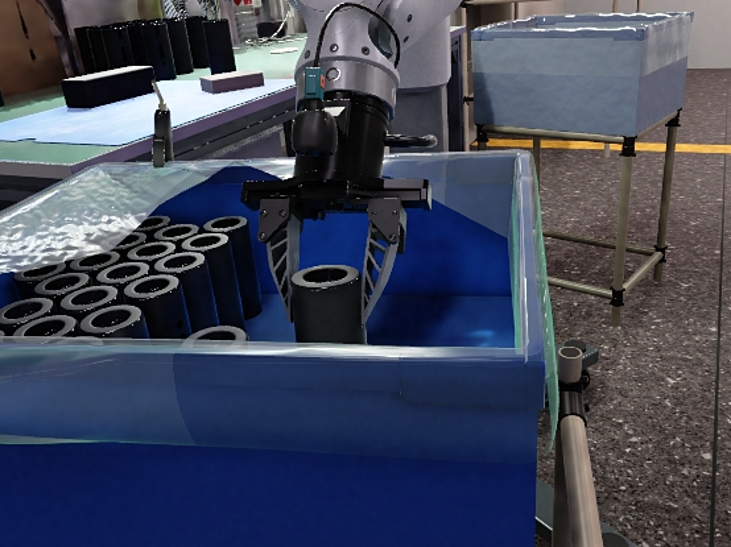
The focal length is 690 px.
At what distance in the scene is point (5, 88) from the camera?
1418 millimetres

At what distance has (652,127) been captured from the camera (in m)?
1.99

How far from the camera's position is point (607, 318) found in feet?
7.14

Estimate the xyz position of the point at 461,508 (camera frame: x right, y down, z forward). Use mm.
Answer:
(57, 141, 411)

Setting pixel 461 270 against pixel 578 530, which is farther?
pixel 461 270

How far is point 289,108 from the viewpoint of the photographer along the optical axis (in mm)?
1248

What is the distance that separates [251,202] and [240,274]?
0.26 meters

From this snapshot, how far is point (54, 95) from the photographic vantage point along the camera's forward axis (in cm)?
137.4

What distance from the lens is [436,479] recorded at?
40.6 cm

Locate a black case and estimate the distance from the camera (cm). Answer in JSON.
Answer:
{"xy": [104, 82], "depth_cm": 117.6}

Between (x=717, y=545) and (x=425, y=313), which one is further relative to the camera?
(x=717, y=545)

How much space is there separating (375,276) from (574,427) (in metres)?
0.29

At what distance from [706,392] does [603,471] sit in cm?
44.4

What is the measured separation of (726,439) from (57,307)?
1535 mm

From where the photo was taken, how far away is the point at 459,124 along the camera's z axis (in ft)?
6.85

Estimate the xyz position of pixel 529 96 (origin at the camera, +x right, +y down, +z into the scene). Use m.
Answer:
(0.486, -0.523, 2.027)

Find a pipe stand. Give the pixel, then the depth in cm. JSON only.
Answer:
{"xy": [569, 477], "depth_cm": 71.3}

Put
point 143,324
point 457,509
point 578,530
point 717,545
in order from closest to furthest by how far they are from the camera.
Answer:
1. point 457,509
2. point 143,324
3. point 578,530
4. point 717,545

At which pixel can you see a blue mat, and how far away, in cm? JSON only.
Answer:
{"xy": [67, 127], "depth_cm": 102.7}

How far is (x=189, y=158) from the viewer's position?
3.322 ft
